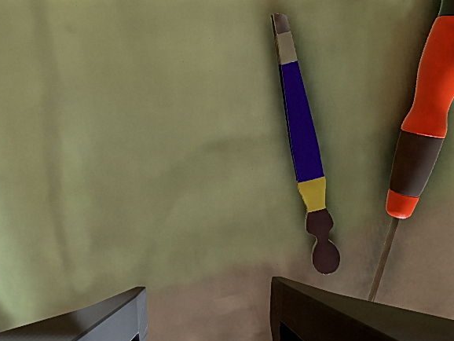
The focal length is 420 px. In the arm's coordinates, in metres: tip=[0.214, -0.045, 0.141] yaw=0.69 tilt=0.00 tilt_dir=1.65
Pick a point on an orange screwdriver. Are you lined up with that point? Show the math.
Orange screwdriver: pixel (432, 126)
Going straight down, the gripper lands at: (206, 234)
Error right in the image ≈ 0.077 m
Error up in the image ≈ 0.045 m
Image right, in the arm's axes = (cos(yaw), sin(yaw)) = (cos(0.69), sin(0.69)) = (0.771, 0.637)
Image up, in the arm's axes = (-sin(yaw), cos(yaw)) = (-0.637, 0.771)
Move = error right · image right + error up · image up = 0.077 · (0.771, 0.637) + 0.045 · (-0.637, 0.771) = (0.031, 0.084) m
Goal = tip + move = (0.214, -0.045) + (0.031, 0.084) = (0.245, 0.039) m
Length of the move = √(0.031² + 0.084²) = 0.090 m
Lined up (within 0.02 m)? 0.090 ≥ 0.02, so no
